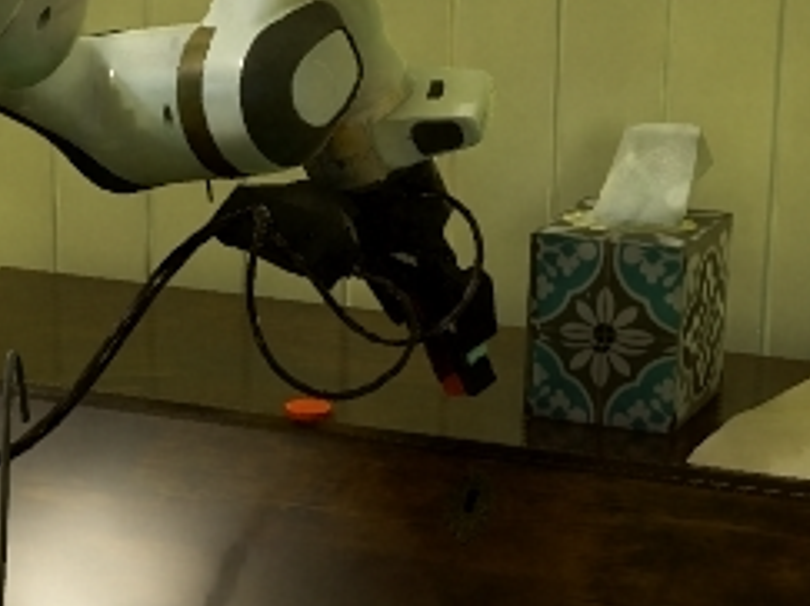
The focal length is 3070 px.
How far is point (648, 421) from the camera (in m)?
2.086
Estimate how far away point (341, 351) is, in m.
2.256
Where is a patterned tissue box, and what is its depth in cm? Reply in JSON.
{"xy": [598, 361], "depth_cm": 208.3}
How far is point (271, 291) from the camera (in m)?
2.408
